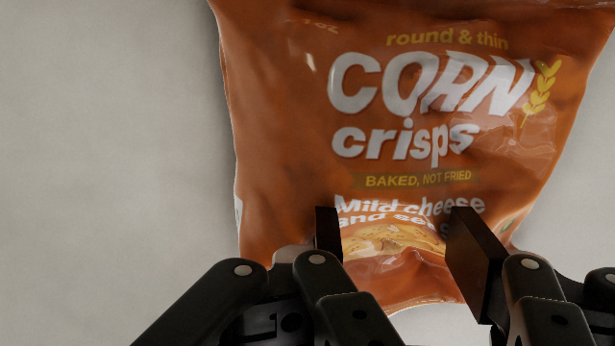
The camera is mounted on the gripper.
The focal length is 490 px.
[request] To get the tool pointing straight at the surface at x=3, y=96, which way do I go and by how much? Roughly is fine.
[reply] left: 0.15 meters; up: 0.04 meters
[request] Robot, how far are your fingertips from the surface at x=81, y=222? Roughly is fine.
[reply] approx. 0.13 meters
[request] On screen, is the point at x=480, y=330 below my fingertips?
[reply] yes
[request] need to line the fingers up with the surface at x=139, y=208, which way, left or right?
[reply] left
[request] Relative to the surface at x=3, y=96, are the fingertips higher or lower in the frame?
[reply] lower
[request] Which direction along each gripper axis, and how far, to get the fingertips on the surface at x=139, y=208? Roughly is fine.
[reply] left: 0.10 meters; down: 0.01 meters; forward: 0.04 meters
